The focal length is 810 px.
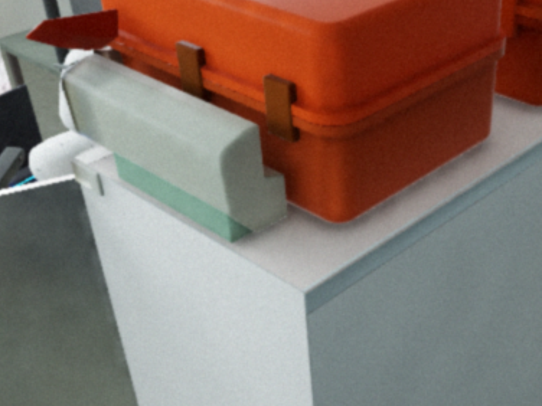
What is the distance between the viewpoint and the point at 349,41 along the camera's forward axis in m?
0.85

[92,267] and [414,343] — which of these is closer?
[414,343]

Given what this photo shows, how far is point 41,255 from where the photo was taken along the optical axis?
1.24 m

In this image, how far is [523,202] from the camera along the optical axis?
3.730 feet

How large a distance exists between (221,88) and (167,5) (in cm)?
12.5

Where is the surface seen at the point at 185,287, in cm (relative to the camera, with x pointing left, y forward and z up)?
(11.1, 107.4, -11.1)

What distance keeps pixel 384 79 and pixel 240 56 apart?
0.17m

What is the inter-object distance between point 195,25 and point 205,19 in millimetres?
25

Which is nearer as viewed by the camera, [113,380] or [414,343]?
[414,343]

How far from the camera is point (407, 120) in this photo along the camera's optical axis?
0.96 m

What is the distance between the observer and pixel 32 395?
1353 millimetres

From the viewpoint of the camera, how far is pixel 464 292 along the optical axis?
1.11m

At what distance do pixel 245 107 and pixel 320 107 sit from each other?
13.4 centimetres

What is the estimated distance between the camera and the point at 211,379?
1.14 meters

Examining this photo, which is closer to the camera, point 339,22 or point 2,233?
point 339,22

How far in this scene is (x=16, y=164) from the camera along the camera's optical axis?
1.58 metres

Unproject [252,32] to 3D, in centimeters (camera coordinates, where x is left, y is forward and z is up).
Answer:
(1.8, 92.0, 18.7)
